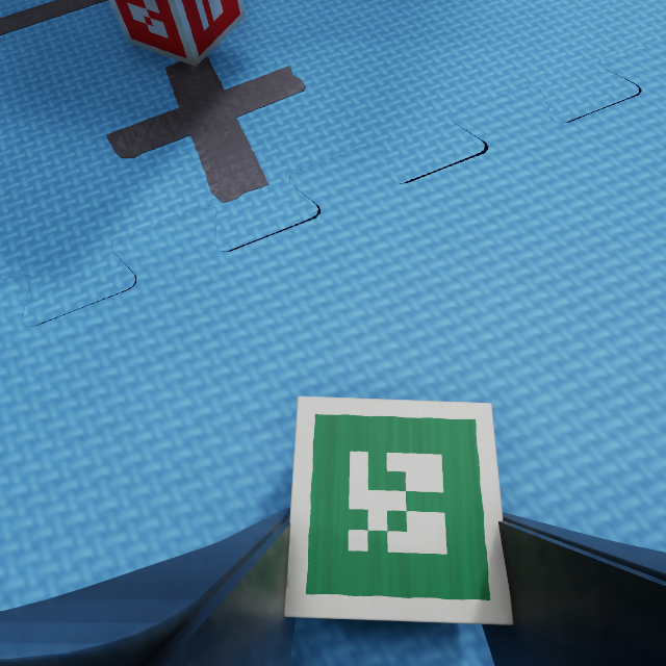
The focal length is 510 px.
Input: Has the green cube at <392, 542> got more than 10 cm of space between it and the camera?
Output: no
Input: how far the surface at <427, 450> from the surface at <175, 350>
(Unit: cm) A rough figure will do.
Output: Somewhere around 8 cm.
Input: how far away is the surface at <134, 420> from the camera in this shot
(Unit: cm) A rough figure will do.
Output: That's 13 cm.
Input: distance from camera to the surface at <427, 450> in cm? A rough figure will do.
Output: It's about 8 cm away.
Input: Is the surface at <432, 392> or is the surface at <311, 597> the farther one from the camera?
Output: The surface at <432, 392>, it's more distant.
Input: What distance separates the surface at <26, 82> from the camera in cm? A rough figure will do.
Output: Roughly 19 cm.
